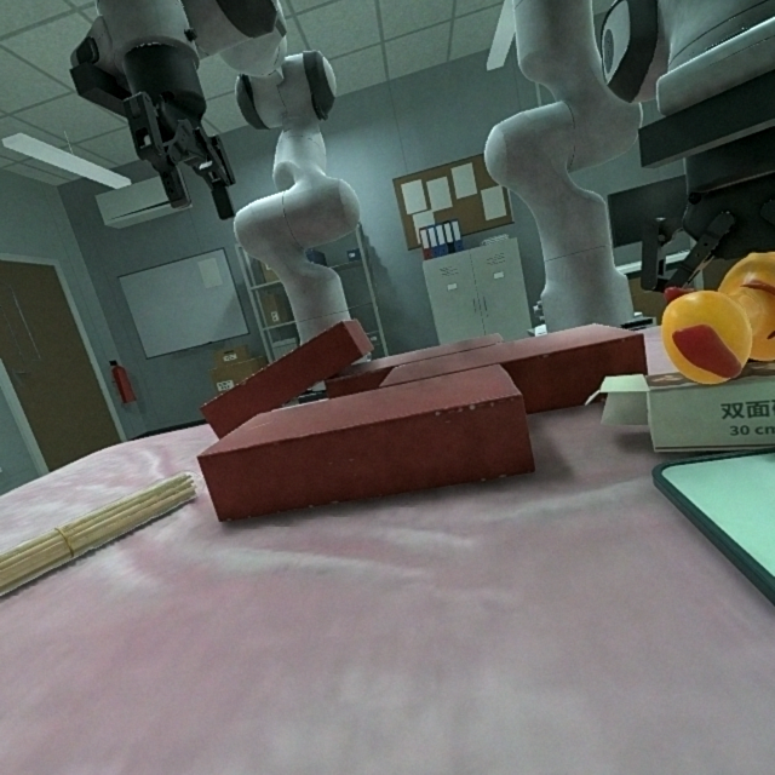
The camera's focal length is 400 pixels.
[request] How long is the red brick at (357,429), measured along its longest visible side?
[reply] 22.9 centimeters.
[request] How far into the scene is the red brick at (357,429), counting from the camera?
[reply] 26.5 centimeters.
